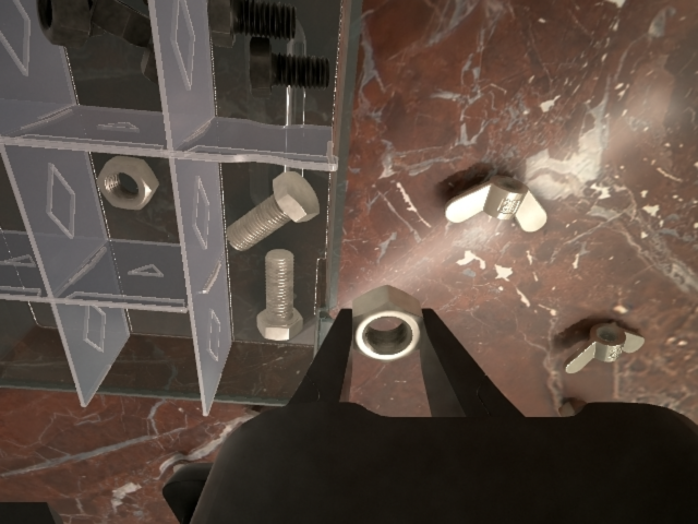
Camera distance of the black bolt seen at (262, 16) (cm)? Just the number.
16.9
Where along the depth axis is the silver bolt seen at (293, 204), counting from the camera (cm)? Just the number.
19.9
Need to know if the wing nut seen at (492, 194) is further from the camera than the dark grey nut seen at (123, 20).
Yep
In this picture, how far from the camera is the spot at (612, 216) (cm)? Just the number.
23.1
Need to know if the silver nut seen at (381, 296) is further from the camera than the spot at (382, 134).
Nope
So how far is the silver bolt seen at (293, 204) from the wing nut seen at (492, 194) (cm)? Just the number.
9.7
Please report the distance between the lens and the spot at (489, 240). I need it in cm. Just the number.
23.9
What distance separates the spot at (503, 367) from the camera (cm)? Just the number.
29.0
